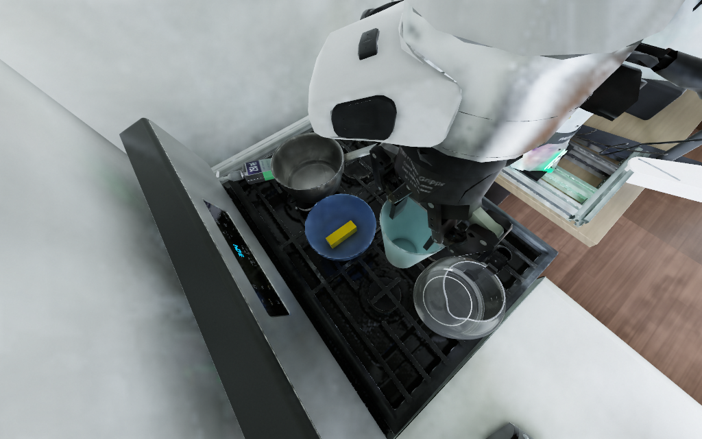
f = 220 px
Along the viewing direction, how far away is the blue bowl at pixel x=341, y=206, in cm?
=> 58.4
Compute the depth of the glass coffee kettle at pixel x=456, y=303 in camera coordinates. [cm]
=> 48.2
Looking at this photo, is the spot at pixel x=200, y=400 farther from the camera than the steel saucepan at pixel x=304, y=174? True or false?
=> false
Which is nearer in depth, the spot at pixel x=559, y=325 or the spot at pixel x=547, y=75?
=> spot at pixel x=547, y=75
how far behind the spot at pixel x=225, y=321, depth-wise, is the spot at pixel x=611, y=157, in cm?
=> 47.6
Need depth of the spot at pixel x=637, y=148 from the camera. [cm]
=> 71.1
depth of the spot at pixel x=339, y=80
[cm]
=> 9.9
